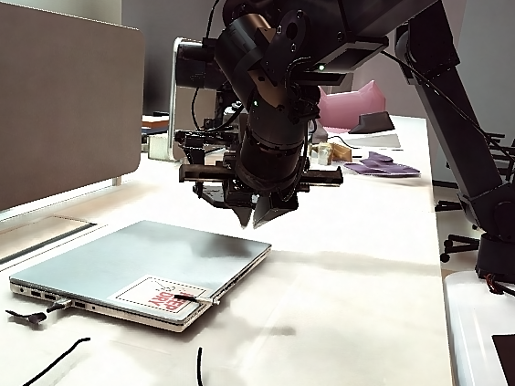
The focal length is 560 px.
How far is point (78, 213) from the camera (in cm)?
102.3
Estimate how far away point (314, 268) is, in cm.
83.1
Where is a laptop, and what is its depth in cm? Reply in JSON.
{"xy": [144, 255], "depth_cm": 75.8}
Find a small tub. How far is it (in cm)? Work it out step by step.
Pixel: (329, 149)
Endpoints: (325, 165), (327, 142)
Size in pixels = √((327 - 325)² + (165 - 142)²) = 23 px
True size ≈ 7.5 cm
Depth = focal length · true size / size in pixels = 560 · 7.5 / 23 = 182.6 cm
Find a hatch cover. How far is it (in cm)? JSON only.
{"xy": [8, 245], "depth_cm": 82.2}
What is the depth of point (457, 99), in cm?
77.0
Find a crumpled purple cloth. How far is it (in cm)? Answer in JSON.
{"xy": [379, 165], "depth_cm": 178.2}
